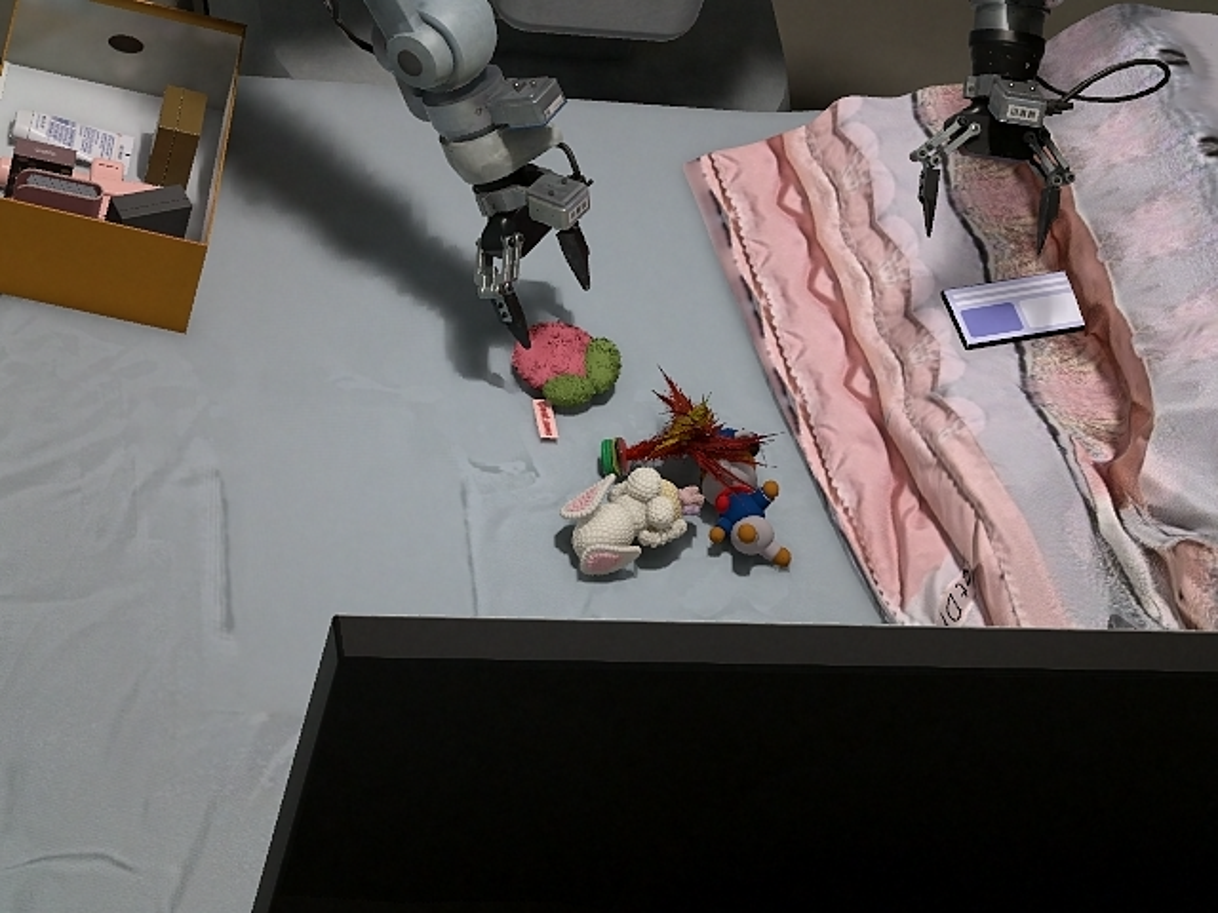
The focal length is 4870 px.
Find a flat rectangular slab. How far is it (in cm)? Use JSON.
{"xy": [1021, 297], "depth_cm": 449.0}
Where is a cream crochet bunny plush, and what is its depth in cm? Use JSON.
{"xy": [628, 516], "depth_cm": 429.6}
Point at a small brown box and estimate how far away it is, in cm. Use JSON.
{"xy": [176, 155], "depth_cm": 445.5}
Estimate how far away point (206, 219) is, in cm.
442.4
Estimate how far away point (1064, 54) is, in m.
4.593
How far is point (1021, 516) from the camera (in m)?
4.274
